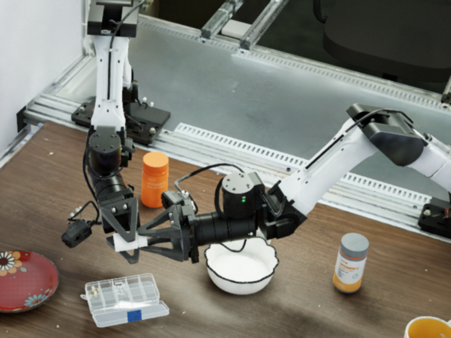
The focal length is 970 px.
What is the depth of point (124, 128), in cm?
185.2
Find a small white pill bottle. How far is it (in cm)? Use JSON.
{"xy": [124, 244], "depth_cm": 170.1}
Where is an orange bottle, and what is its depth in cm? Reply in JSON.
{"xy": [151, 182], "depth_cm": 194.3}
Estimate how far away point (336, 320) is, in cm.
177.6
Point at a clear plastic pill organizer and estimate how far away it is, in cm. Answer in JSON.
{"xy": [122, 308], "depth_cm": 174.2}
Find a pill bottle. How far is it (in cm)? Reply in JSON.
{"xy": [349, 268], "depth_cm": 179.4}
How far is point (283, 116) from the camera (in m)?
2.282
